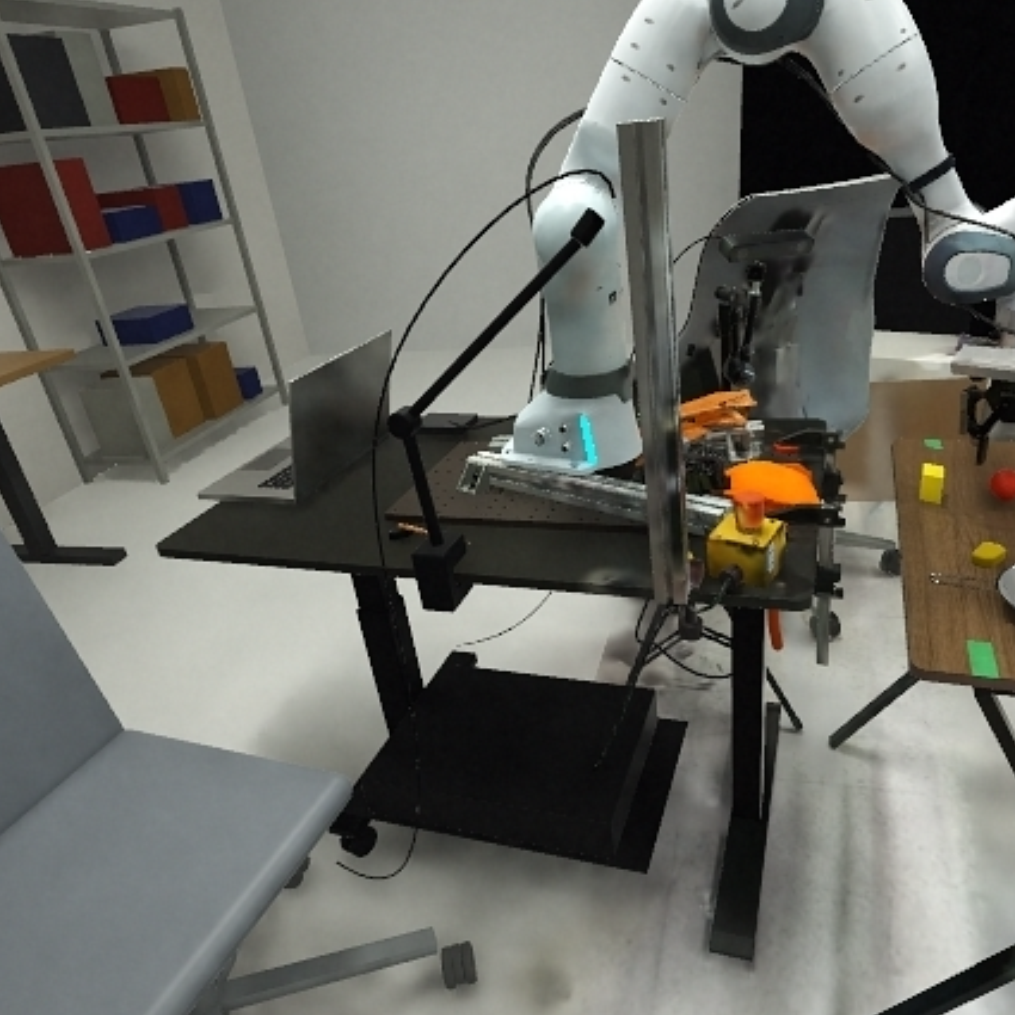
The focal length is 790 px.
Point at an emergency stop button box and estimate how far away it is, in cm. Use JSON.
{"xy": [739, 552], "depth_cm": 95.9}
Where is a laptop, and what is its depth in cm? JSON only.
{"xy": [347, 400], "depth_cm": 138.9}
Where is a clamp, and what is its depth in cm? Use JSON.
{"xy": [822, 591], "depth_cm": 108.6}
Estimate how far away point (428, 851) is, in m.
1.551
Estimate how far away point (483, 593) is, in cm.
237.8
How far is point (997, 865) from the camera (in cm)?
140.0
